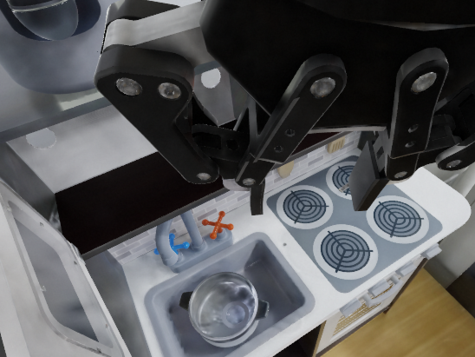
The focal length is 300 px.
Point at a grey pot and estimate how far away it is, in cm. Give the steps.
Position in the image: (207, 301)
Opposite edges: (201, 281), (249, 336)
Size in pixels = √((249 - 201)² + (336 - 281)²) = 73 px
Physical size ≈ 13.0 cm
Distance = focal length × physical size / size in pixels = 300 × 13.0 / 73 = 53.4 cm
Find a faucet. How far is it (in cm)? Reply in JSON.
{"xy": [170, 258], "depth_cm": 43.6}
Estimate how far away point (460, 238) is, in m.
1.003
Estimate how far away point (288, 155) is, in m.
0.100
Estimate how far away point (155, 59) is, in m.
0.073
